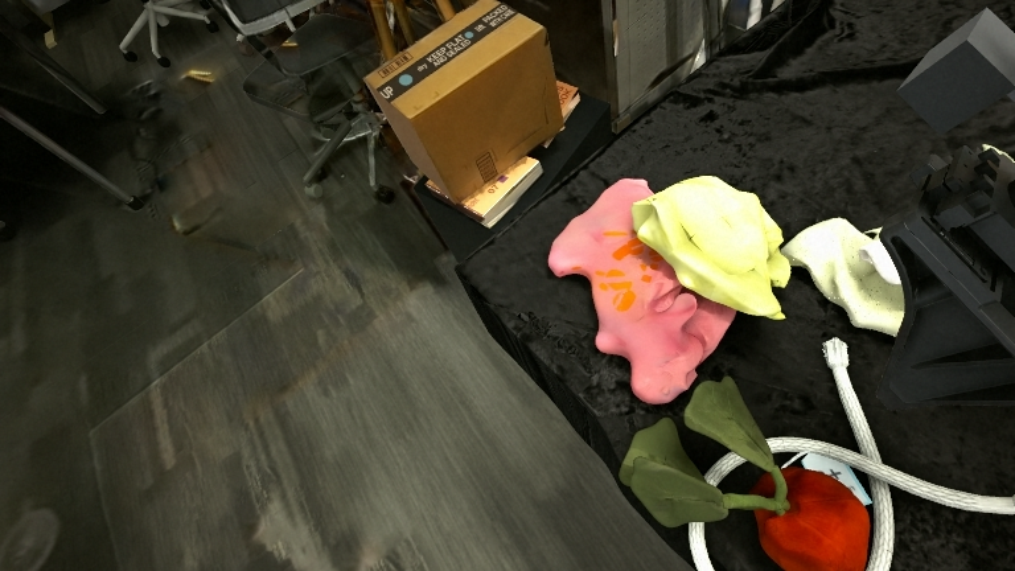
please estimate depth for the office chair at (309, 91)
[A] 159.4 cm
[B] 75.8 cm
[C] 334.8 cm
[D] 36.1 cm
A
please estimate depth for the white rope at (1001, 506)
[A] 22.2 cm
[B] 32.6 cm
B
please estimate depth for the pale yellow cloth at (743, 242)
[A] 6.7 cm
[B] 24.2 cm
[C] 46.0 cm
[D] 12.7 cm
C
please estimate depth for the closed cardboard box
[A] 95.1 cm
[B] 43.8 cm
A
please estimate depth for the plush vegetable
[A] 32.8 cm
[B] 10.6 cm
[C] 57.7 cm
[D] 18.6 cm
A
What's the actual width of the pale yellow cloth at (743, 242)?
[A] 27.3 cm
[B] 16.7 cm
[C] 10.2 cm
[D] 6.2 cm
B
How far is the closed cardboard box at (481, 94) from the plush vegetable at (829, 518)?
[A] 163.8 cm
[B] 46.3 cm
[C] 87.1 cm
[D] 308.0 cm
C
